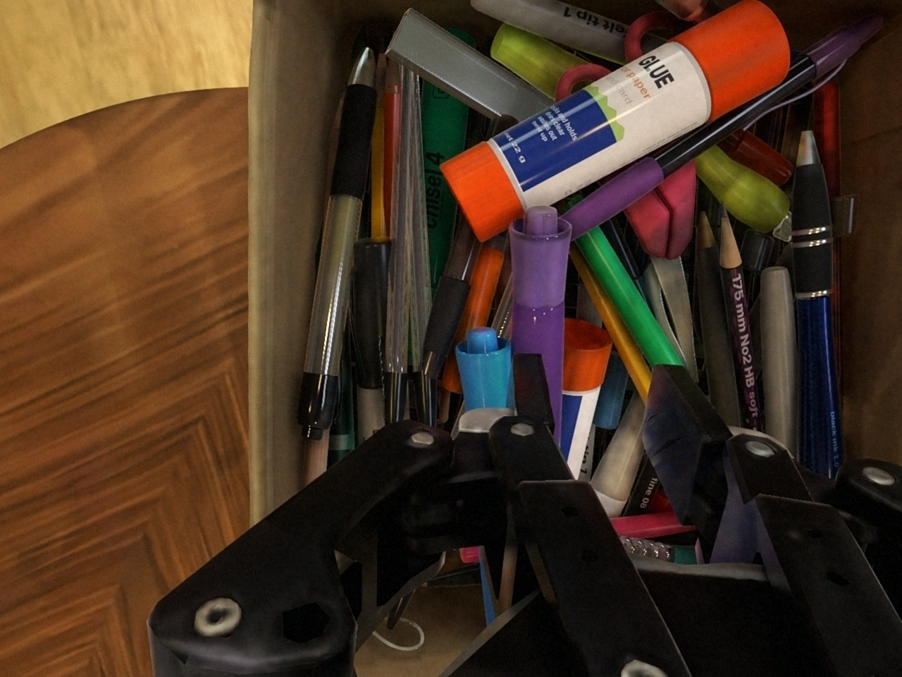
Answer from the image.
Question: Sideways move to line up with the ballpoint seen at column 818, row 396, please.
Options: 8 centimetres to the right | 8 centimetres to the left
Answer: 8 centimetres to the right

Question: Work out how far the glue stick seen at column 671, row 89 is from the camera's viewpoint.
Options: 28 centimetres | 19 centimetres | 8 centimetres | 12 centimetres
Answer: 19 centimetres

Question: Report the glue stick seen at column 671, row 89's offset above or below the gripper's aim line in the gripper's own frame.
Options: 7 centimetres up | 7 centimetres down
Answer: 7 centimetres up

